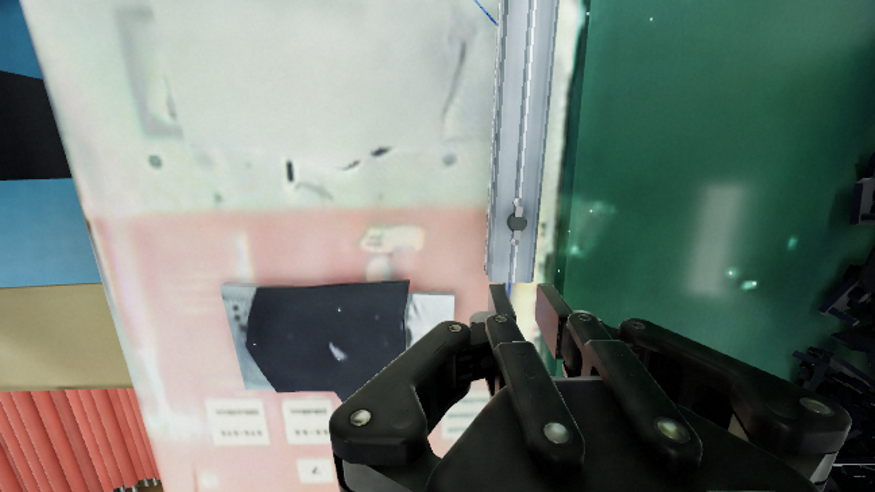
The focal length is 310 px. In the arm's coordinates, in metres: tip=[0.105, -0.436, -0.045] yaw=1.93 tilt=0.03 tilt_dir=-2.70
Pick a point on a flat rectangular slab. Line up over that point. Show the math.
Flat rectangular slab: pixel (237, 314)
Going straight down, the gripper lands at: (509, 281)
Gap right in the picture ≈ -0.195 m
Gap up in the picture ≈ -0.037 m
Picture right, in the arm's axes = (cos(yaw), sin(yaw)) = (cos(1.93), sin(1.93)) = (-0.352, 0.936)
Picture up, in the arm's axes = (-sin(yaw), cos(yaw)) = (-0.936, -0.352)
Move = gap right × picture right + gap up × picture up = -0.195 × (-0.352, 0.936) + (-0.037) × (-0.936, -0.352) = (0.103, -0.169) m
New position = tip + move = (0.105, -0.436) + (0.103, -0.169) = (0.208, -0.605) m
Distance to move = √(0.103² + (-0.169)²) = 0.198 m
Already lined up (within 0.02 m)? 0.198 ≥ 0.02, so no
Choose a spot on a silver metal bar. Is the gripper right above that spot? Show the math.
Silver metal bar: pixel (521, 50)
Going straight down, the gripper lands at: (509, 281)
Gap right in the picture ≈ 0.000 m
Gap up in the picture ≈ 0.131 m
Picture right, in the arm's axes = (cos(yaw), sin(yaw)) = (cos(1.93), sin(1.93)) = (-0.352, 0.936)
Picture up, in the arm's axes = (-sin(yaw), cos(yaw)) = (-0.936, -0.352)
Move = gap right × picture right + gap up × picture up = 0.000 × (-0.352, 0.936) + 0.131 × (-0.936, -0.352) = (-0.123, -0.046) m
New position = tip + move = (0.105, -0.436) + (-0.123, -0.046) = (-0.018, -0.482) m
Distance to move = √((-0.123)² + (-0.046)²) = 0.131 m
Lined up (within 0.02 m)? 0.131 ≥ 0.02, so no
